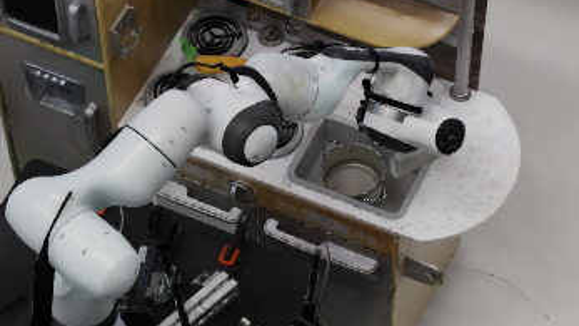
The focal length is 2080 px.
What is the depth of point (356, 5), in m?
4.016
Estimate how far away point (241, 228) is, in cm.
378.9
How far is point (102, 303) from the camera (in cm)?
345.2
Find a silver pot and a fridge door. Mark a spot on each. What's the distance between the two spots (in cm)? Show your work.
Silver pot: pixel (344, 176), depth ≈ 416.8 cm
Fridge door: pixel (72, 20), depth ≈ 385.0 cm
Difference in the image plane ≈ 56.8 cm
Depth difference = 416.8 − 385.0 = 31.8 cm
Straight-line distance = √(difference in the image plane² + depth difference²) = √(56.8² + 31.8²) = 65.1 cm
